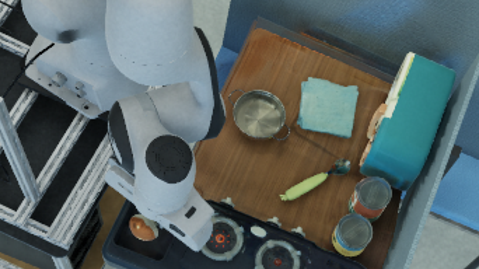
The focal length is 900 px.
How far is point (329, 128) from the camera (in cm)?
174.8
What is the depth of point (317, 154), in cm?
173.4
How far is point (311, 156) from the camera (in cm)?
173.1
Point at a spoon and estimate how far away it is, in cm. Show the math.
Location: (342, 164)
Edge pixels: (280, 196), (349, 162)
Size in the image = sqrt((349 - 280)^2 + (196 - 162)^2) = 77 px
Actual size ≈ 15.1 cm
Distance from the camera = focal length * actual size / size in the image = 900 * 15.1 / 77 = 176.5 cm
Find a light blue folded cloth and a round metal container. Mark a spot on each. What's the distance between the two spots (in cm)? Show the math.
Light blue folded cloth: at (335, 118), depth ≈ 175.7 cm
Round metal container: at (268, 116), depth ≈ 173.7 cm
Offset across the image ≈ 12.9 cm
Depth offset = 175.7 - 173.7 = 2.0 cm
Total distance = sqrt(offset across the image^2 + depth offset^2) = sqrt(12.9^2 + 2.0^2) = 13.1 cm
